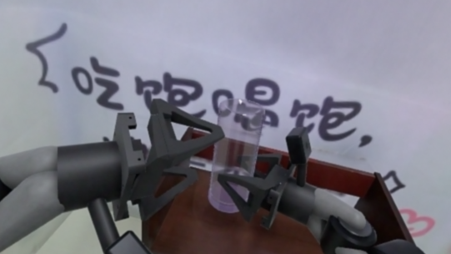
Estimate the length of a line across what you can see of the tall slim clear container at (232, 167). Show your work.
Real size ≈ 18.5 cm
Edges: (225, 212), (243, 99)
Size in pixels = √((243 - 225)² + (212 - 99)²) = 114 px
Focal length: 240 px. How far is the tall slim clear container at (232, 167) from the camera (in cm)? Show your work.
Distance = focal length × real size / size in pixels = 240 × 18.5 / 114 = 38.9 cm
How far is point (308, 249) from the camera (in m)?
0.427
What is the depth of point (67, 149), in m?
0.206
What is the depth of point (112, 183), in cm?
21.1
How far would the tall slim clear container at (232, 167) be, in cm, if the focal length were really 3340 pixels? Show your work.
Distance = focal length × real size / size in pixels = 3340 × 18.5 / 114 = 542.0 cm
